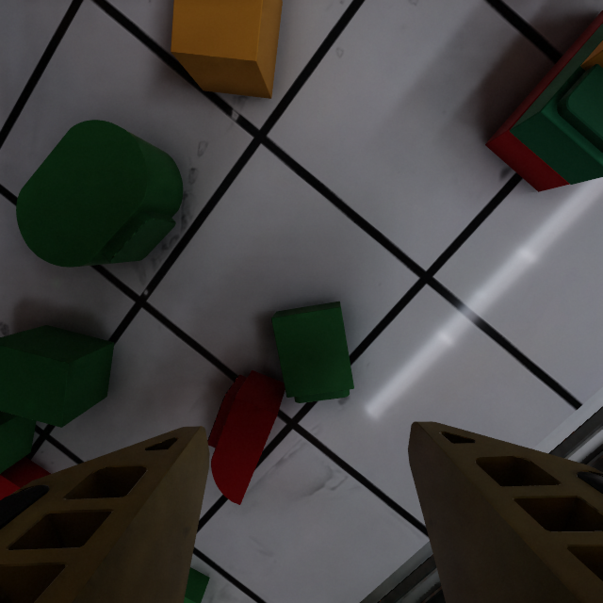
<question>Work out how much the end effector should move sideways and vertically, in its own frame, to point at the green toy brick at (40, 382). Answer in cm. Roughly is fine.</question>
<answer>left: 12 and down: 2</answer>
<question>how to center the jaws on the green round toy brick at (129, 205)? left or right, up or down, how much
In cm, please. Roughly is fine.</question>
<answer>left: 7 and up: 5</answer>
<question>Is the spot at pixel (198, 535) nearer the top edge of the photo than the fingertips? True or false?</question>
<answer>False.</answer>
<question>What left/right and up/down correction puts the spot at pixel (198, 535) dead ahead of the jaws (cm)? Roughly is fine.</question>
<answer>left: 6 and down: 13</answer>
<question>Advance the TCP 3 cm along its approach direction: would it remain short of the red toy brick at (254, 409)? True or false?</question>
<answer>True.</answer>
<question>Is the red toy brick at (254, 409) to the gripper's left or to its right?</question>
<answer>left</answer>
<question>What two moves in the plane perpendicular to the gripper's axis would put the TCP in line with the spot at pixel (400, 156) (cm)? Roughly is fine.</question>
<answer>right: 4 and up: 7</answer>
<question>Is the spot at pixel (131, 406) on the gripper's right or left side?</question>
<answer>left</answer>
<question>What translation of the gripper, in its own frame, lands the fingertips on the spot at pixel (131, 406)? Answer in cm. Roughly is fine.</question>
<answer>left: 9, down: 5 and forward: 8</answer>
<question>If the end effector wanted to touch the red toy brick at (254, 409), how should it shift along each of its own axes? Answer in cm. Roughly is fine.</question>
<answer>left: 2, down: 3 and forward: 4</answer>
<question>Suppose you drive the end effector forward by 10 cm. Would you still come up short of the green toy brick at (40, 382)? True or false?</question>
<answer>False.</answer>
